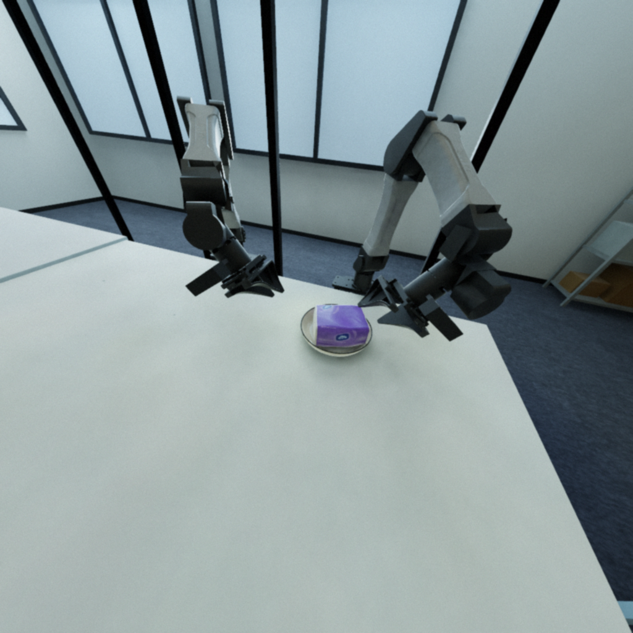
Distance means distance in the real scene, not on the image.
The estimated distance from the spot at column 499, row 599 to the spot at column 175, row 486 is 42.8 cm.
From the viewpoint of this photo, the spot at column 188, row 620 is 22.1 cm away.
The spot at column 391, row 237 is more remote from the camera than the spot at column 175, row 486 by 27.5 cm.
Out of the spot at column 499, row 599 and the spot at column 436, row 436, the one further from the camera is the spot at column 436, row 436.
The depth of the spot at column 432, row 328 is 60.9 cm.
